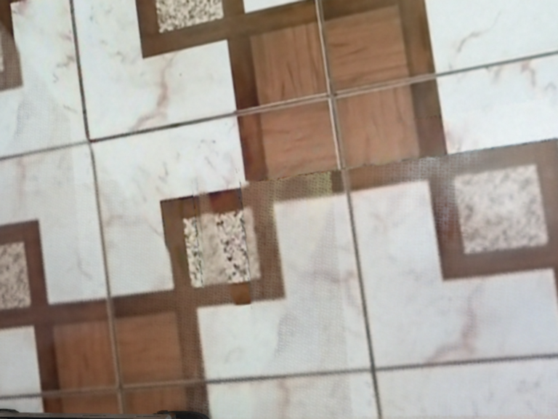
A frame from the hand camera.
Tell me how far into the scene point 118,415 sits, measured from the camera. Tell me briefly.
The z-distance from the camera to point 118,415 is 85.5 centimetres.
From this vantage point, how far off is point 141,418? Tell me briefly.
From the viewpoint of this photo, point 141,418 is 83.4 centimetres away.
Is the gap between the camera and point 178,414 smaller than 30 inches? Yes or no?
no
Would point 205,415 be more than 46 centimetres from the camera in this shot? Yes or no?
yes
